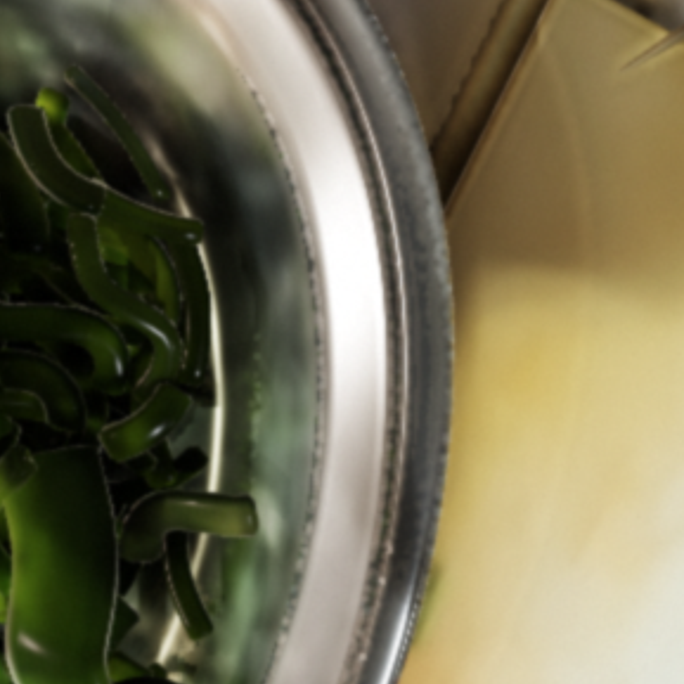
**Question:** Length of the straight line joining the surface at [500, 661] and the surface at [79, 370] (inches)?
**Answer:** 4.3 in

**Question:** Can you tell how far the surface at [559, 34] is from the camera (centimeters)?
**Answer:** 18.5 cm

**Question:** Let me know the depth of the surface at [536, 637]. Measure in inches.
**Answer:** 8.1 in

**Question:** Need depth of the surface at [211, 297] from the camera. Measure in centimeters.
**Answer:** 20.6 cm

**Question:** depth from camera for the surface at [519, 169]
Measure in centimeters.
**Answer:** 19.0 cm

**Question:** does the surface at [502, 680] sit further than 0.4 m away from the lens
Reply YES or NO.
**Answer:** NO

